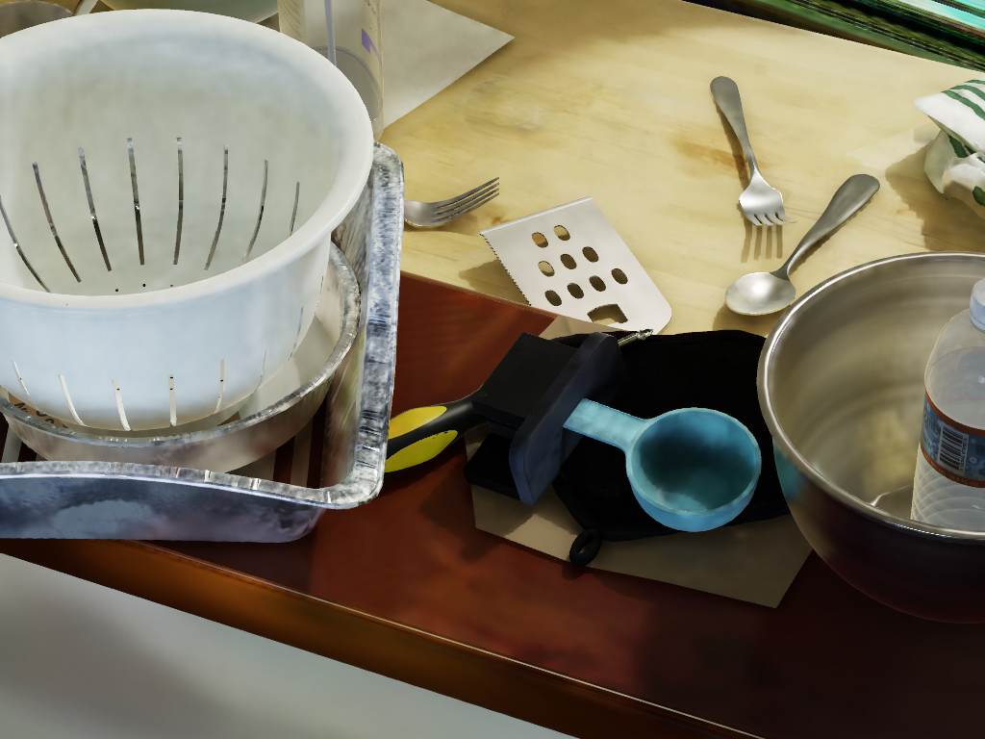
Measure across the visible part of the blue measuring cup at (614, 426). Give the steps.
True size ~ 15.8 cm
Opposite edges: (471, 402), (760, 451)
Size in the image = sqrt((760 - 471)**2 + (451 - 402)**2) = 293 px
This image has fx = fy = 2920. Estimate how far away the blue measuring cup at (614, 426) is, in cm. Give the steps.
Distance from the camera = focal length * true size / size in the image = 2920 * 15.8 / 293 = 157.5 cm
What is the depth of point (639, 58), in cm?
216.0
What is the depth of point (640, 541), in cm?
156.6
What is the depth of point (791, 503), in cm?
149.4
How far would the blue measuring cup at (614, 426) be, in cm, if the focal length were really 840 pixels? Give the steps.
Distance from the camera = focal length * true size / size in the image = 840 * 15.8 / 293 = 45.3 cm
